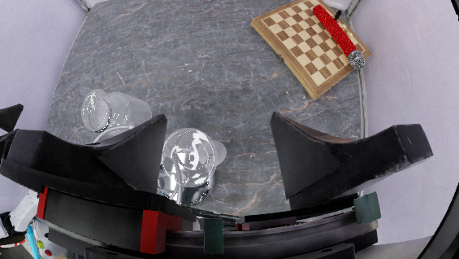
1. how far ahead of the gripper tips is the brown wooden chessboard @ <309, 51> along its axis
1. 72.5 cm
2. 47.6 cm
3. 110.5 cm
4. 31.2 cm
4.
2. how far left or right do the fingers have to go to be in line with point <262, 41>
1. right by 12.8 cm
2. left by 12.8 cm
1.
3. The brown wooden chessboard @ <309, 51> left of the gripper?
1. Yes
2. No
2.
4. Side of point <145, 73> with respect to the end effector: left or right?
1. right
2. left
2.
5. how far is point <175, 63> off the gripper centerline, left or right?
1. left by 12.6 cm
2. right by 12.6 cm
1.
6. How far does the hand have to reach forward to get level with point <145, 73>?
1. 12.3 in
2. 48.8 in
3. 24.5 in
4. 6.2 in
1.
